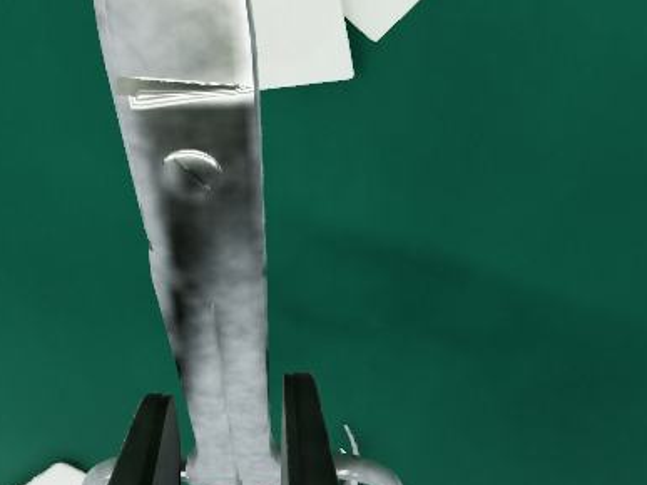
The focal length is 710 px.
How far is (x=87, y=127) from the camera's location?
0.479 ft

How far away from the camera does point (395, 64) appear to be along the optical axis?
5.13 inches

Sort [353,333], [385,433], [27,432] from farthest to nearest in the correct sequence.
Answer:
[27,432], [385,433], [353,333]

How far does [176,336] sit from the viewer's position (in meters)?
0.082

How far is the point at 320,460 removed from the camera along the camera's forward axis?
0.079m

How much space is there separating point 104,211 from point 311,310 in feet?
0.174

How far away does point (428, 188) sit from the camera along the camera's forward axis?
145 millimetres

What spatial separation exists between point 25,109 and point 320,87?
0.204ft

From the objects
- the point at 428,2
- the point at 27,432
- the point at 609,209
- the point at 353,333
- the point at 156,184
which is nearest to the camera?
the point at 156,184

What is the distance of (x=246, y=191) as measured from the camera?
2.52 inches

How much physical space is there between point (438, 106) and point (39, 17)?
0.078 metres

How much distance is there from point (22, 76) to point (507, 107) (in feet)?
0.312

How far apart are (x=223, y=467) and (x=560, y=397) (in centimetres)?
9.9

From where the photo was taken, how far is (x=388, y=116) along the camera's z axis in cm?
13.7

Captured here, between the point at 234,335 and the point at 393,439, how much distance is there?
123 millimetres

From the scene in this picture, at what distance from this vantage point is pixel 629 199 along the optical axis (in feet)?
0.465

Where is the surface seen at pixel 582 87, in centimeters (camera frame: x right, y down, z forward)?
(4.6, -2.8, 12.9)

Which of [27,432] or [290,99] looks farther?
[27,432]

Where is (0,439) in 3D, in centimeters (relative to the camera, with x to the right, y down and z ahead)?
(-10.0, 6.1, 21.8)

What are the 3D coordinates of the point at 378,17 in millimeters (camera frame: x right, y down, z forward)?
(10, -39, 124)

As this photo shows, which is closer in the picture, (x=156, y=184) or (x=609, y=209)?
(x=156, y=184)

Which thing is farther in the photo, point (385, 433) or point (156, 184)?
point (385, 433)

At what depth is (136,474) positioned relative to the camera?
0.080m
